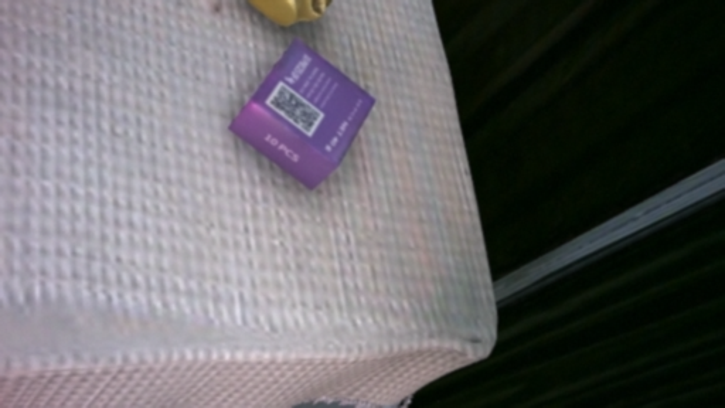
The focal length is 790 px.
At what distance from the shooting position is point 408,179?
55.6 centimetres

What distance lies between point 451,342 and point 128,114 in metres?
0.25

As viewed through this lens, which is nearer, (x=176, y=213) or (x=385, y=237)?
(x=176, y=213)

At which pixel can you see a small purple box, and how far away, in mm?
(303, 126), 480 mm

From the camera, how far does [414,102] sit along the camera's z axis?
591 mm

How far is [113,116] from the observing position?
458mm

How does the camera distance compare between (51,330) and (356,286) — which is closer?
(51,330)

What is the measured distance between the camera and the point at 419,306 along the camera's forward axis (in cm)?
51.4

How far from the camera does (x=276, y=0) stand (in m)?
0.53

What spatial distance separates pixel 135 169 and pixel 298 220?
0.338 ft

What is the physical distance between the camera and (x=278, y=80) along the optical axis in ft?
1.59

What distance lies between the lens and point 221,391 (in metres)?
0.49

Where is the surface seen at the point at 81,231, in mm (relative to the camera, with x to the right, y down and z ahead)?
(-149, 15, 420)

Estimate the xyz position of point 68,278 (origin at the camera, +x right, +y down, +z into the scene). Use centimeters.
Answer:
(-15.0, 3.8, 40.6)

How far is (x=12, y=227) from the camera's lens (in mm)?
402

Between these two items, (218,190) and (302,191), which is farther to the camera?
(302,191)

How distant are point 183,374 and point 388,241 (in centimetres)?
16.0

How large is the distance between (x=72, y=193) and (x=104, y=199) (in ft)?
0.05
